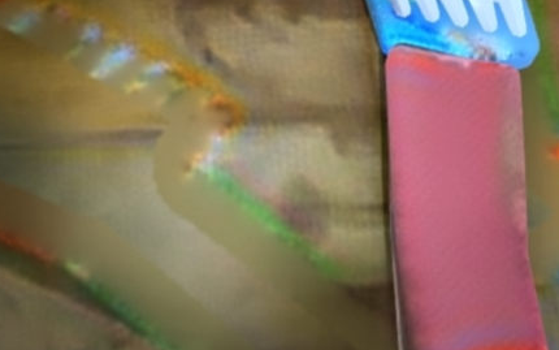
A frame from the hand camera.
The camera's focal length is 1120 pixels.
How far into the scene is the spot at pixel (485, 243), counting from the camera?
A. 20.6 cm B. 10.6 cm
A
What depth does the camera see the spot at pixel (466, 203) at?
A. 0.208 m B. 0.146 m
A
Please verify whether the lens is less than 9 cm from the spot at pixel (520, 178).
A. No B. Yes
A
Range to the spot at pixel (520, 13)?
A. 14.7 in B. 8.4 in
B
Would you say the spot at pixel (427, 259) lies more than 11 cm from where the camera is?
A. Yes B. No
A
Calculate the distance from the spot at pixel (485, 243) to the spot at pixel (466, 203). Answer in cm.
0.8 cm
